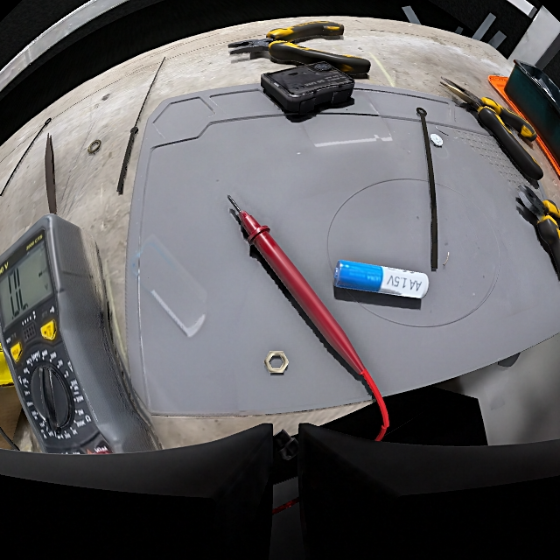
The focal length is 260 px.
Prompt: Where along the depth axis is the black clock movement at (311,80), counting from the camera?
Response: around 5.9 in

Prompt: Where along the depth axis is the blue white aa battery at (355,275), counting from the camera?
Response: around 4.8 in

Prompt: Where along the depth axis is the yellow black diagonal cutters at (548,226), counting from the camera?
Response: around 5.1 in

